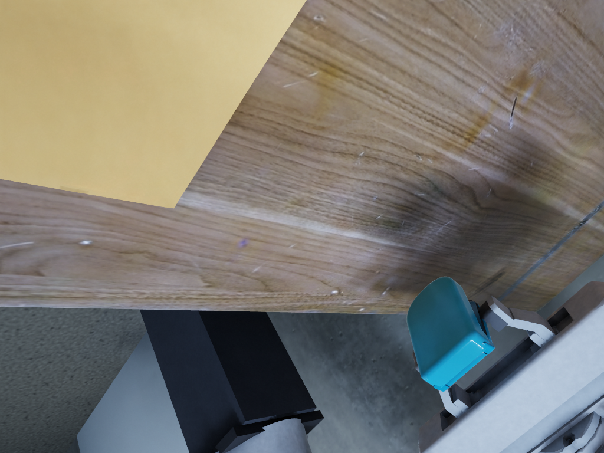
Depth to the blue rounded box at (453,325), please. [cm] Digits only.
35.2
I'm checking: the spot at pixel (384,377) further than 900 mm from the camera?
Yes.
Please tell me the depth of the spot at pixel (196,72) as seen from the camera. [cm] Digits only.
27.1
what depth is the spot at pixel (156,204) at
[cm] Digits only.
32.1
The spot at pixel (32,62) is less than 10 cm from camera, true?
No.
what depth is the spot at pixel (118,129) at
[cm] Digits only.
27.4
